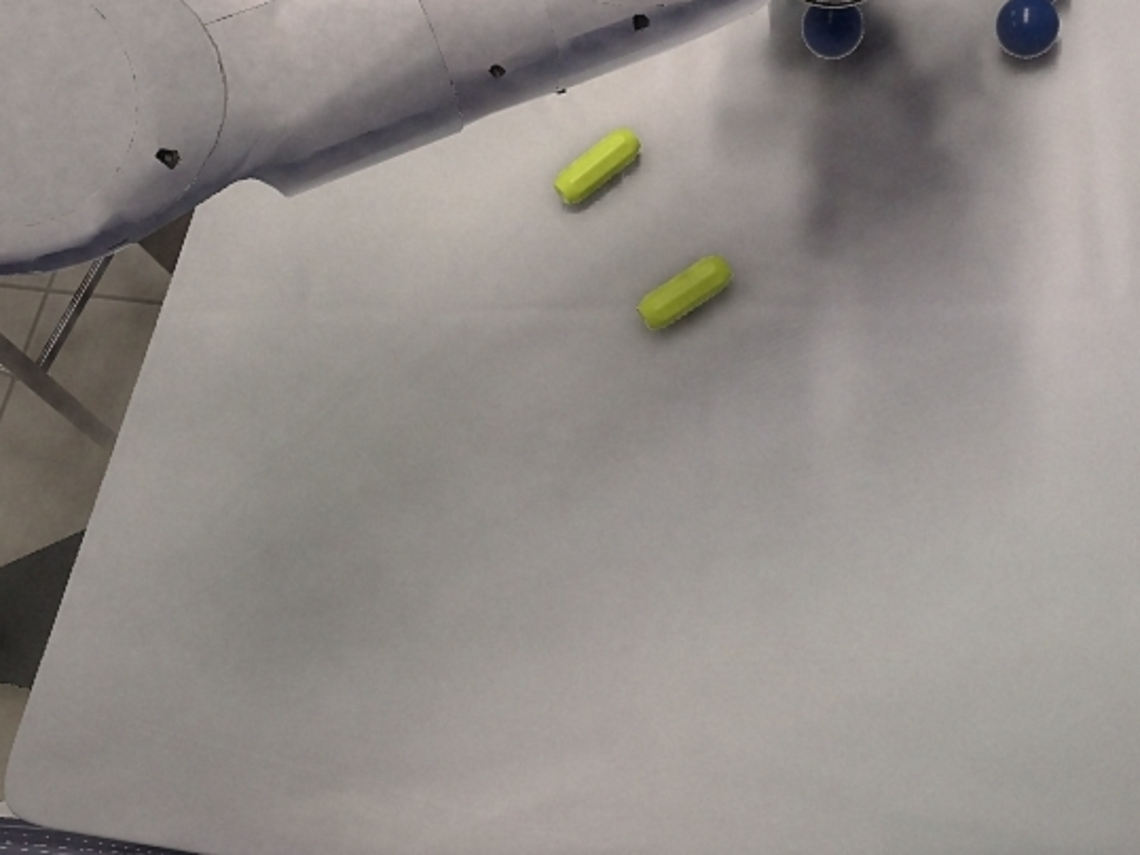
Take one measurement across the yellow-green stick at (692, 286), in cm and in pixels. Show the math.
Real span ≈ 5.3 cm
Opposite edges: (643, 319), (727, 264)
Apparent span = sqrt((727 - 643)^2 + (319 - 264)^2) = 100 px
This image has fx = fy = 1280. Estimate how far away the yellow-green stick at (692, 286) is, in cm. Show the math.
Depth = focal length * real span / apparent span = 1280 * 5.3 / 100 = 67.8 cm
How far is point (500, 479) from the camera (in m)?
0.650
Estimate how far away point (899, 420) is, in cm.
64.8
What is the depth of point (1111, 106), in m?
0.709
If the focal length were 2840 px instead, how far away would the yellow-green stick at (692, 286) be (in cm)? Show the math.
Depth = focal length * real span / apparent span = 2840 * 5.3 / 100 = 150.5 cm
